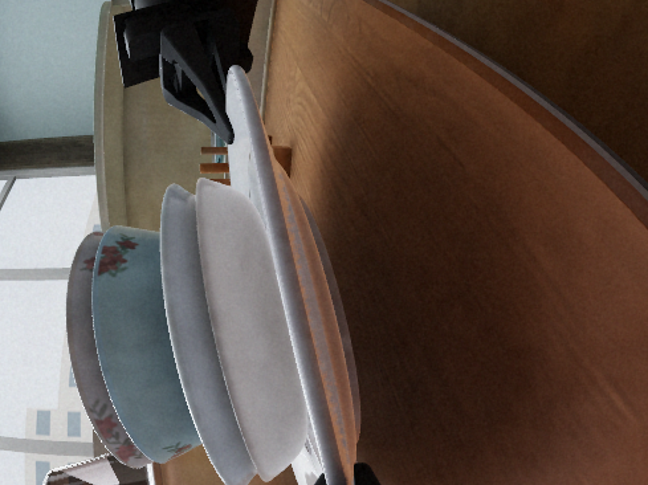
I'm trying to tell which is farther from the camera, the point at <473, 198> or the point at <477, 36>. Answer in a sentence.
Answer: Comparing the point at <473, 198> with the point at <477, 36>, the object at greater depth is the point at <477, 36>.
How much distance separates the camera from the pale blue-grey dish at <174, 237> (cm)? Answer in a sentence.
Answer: The camera is separated from the pale blue-grey dish at <174, 237> by 11.8 cm.
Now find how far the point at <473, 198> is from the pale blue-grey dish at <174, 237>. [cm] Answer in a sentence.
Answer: The vector from the pale blue-grey dish at <174, 237> to the point at <473, 198> has a length of 10.0 cm.
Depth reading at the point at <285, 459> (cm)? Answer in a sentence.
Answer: The picture puts the point at <285, 459> at a depth of 13.0 cm.
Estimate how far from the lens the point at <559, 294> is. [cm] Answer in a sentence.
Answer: Relative to the camera, the point at <559, 294> sits at a depth of 8.4 cm.
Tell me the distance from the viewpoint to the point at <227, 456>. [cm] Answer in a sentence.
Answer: The estimated depth of the point at <227, 456> from the camera is 10.9 cm.
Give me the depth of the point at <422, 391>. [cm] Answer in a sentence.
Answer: The distance from the camera to the point at <422, 391> is 15.0 cm.
